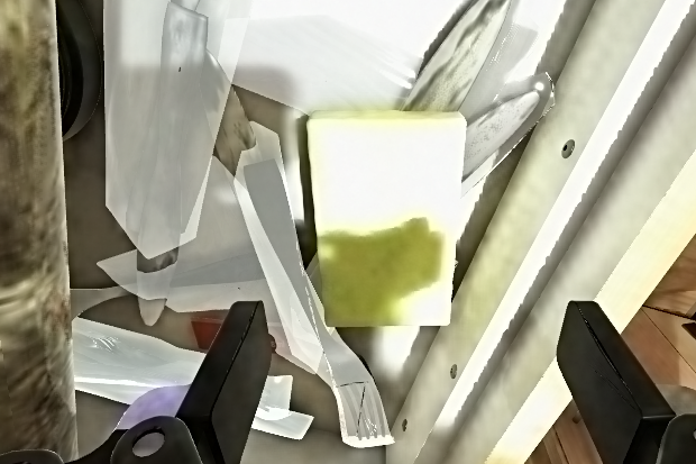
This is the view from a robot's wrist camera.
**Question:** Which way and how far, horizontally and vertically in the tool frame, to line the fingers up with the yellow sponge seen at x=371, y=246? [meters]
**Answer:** left 0.016 m, then down 0.026 m

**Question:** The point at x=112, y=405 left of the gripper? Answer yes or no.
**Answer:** yes

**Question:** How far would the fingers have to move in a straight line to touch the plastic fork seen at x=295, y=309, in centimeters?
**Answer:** ~12.2 cm

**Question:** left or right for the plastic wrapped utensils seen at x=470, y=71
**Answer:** right

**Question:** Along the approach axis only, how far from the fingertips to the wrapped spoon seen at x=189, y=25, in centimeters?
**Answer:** ~9.6 cm

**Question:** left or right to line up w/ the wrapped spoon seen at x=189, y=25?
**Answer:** left

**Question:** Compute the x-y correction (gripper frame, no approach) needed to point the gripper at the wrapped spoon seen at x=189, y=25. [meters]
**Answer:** left 0.090 m, then up 0.070 m

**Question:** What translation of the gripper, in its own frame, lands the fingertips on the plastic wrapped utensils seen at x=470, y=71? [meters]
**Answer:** right 0.028 m, then up 0.052 m, then forward 0.094 m

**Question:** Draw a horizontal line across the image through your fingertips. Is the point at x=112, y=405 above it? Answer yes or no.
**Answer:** no

